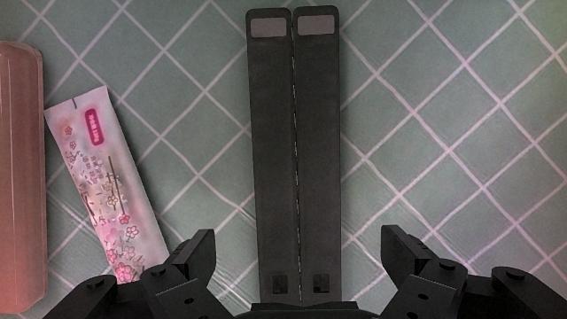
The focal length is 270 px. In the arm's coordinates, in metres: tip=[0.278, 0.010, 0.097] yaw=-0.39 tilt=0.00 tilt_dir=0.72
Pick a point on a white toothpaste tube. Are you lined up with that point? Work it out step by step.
White toothpaste tube: pixel (132, 232)
Where the gripper would land: (294, 211)
Offset right in the image ≈ -0.112 m
Offset up in the image ≈ -0.009 m
Image right, in the arm's axes = (cos(yaw), sin(yaw)) = (cos(-0.39), sin(-0.39)) = (0.925, -0.380)
Image up, in the arm's axes = (-sin(yaw), cos(yaw)) = (0.380, 0.925)
Move = offset right × image right + offset up × image up = -0.112 × (0.925, -0.380) + (-0.009) × (0.380, 0.925) = (-0.107, 0.034) m
Goal = tip + move = (0.278, 0.010) + (-0.107, 0.034) = (0.171, 0.044) m
Length of the move = √((-0.107)² + 0.034²) = 0.112 m
Lined up (within 0.02 m)? 0.112 ≥ 0.02, so no
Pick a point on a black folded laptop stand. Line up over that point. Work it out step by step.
Black folded laptop stand: pixel (273, 93)
Where the gripper would land: (294, 211)
Offset right in the image ≈ -0.013 m
Offset up in the image ≈ 0.081 m
Image right, in the arm's axes = (cos(yaw), sin(yaw)) = (cos(-0.39), sin(-0.39)) = (0.925, -0.380)
Image up, in the arm's axes = (-sin(yaw), cos(yaw)) = (0.380, 0.925)
Move = offset right × image right + offset up × image up = -0.013 × (0.925, -0.380) + 0.081 × (0.380, 0.925) = (0.019, 0.080) m
Goal = tip + move = (0.278, 0.010) + (0.019, 0.080) = (0.297, 0.090) m
Length of the move = √(0.019² + 0.080²) = 0.082 m
Lined up before the move (within 0.02 m)? 0.082 ≥ 0.02, so no
